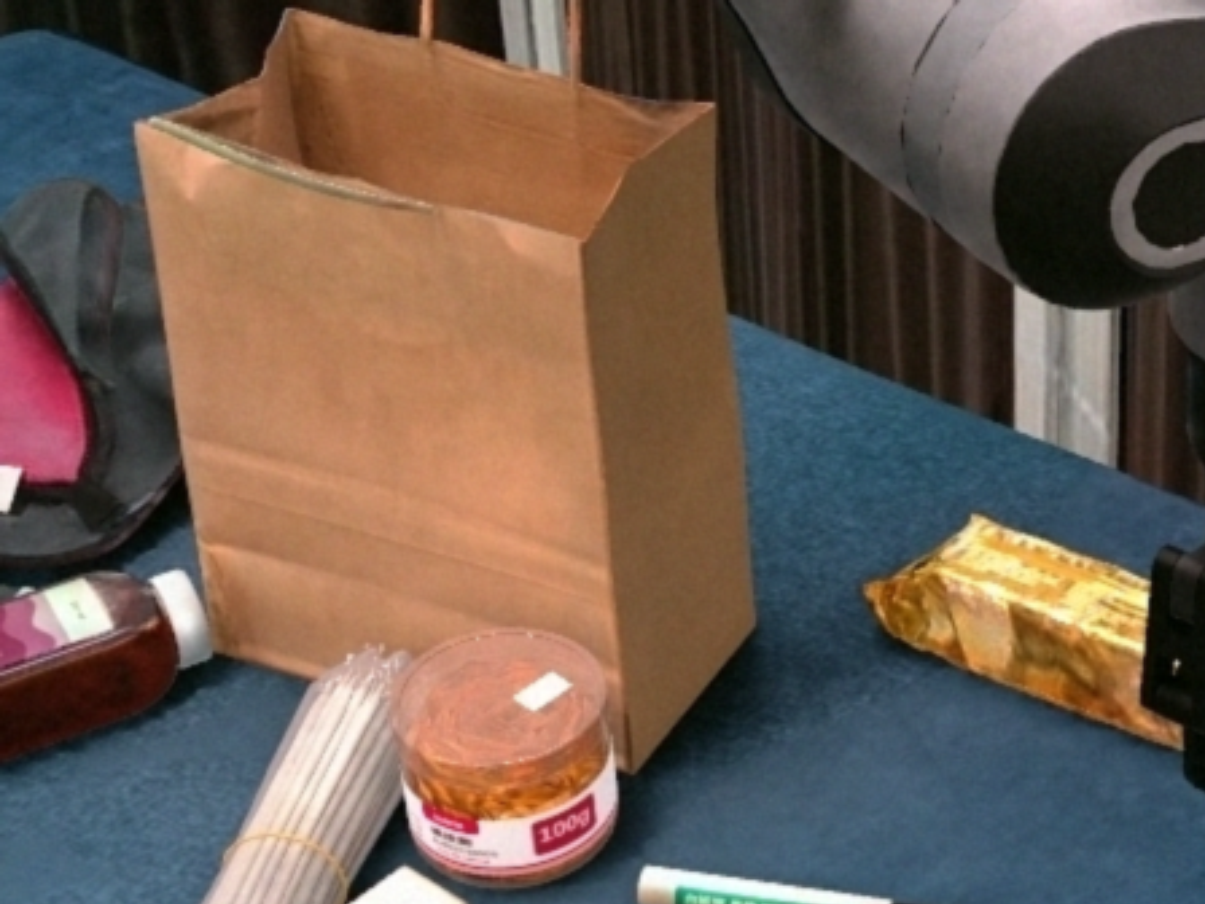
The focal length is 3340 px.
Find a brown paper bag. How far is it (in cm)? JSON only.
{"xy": [431, 313], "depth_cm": 124.8}
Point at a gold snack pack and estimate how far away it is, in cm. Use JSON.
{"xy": [1044, 604], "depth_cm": 134.9}
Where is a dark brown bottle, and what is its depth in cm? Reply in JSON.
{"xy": [127, 638], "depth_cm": 136.2}
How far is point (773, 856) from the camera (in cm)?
129.9
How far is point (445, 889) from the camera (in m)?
1.293
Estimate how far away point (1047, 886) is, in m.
1.279
